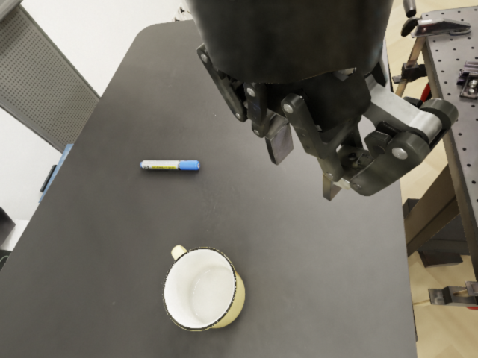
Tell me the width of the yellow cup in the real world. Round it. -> 0.11 m
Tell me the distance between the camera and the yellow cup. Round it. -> 0.40 m
